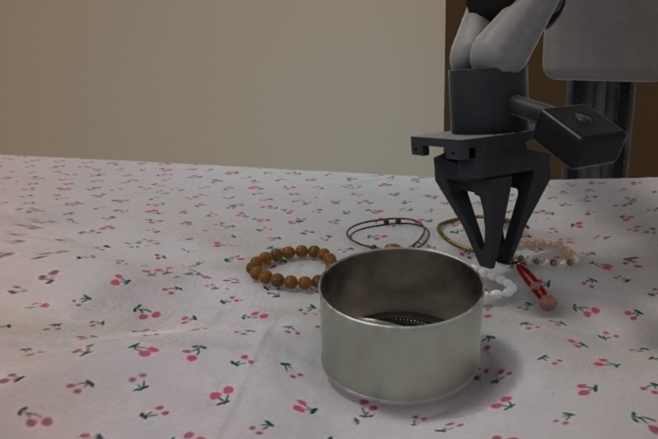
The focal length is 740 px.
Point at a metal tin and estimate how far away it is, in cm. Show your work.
Location: (399, 359)
Endpoints: (320, 326), (481, 326)
Size in pixels = 481 − 320 = 161 px
True size ≈ 9.4 cm
Distance from the camera = focal length × true size ÷ size in pixels = 740 × 9.4 ÷ 161 = 43.2 cm
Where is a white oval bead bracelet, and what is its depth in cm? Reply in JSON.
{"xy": [512, 288], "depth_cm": 54.1}
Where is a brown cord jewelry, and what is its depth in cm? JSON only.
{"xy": [398, 222], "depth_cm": 68.5}
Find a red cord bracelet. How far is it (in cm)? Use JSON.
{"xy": [550, 303], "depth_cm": 51.5}
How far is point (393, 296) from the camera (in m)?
0.50
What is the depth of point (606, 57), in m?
0.99
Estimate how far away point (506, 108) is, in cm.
51.1
